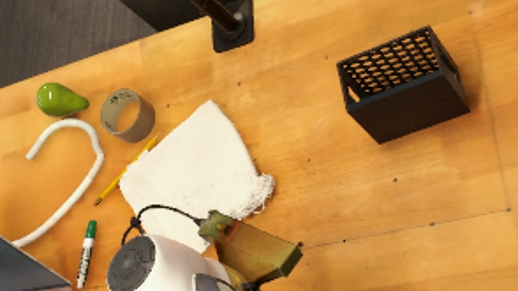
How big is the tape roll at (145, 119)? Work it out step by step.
Actual size ≈ 10.1 cm
Edges: (108, 97), (147, 135)
Size in the image = sqrt((147 - 108)^2 + (135 - 97)^2) = 54 px
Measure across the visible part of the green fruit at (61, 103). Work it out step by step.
Actual size ≈ 8.1 cm
Edges: (37, 91), (76, 111)
Size in the image = sqrt((76 - 37)^2 + (111 - 91)^2) = 44 px
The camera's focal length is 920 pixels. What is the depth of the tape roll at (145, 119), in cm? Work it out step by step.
Distance from the camera = focal length * actual size / size in the image = 920 * 10.1 / 54 = 172.1 cm
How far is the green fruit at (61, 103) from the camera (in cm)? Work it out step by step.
Distance from the camera = focal length * actual size / size in the image = 920 * 8.1 / 44 = 169.4 cm
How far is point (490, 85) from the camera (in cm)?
128.5
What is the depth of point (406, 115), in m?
1.277
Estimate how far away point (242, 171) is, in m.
1.459
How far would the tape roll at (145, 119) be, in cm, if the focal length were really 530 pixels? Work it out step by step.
Distance from the camera = focal length * actual size / size in the image = 530 * 10.1 / 54 = 99.1 cm
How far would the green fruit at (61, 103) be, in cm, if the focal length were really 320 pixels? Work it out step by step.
Distance from the camera = focal length * actual size / size in the image = 320 * 8.1 / 44 = 58.9 cm
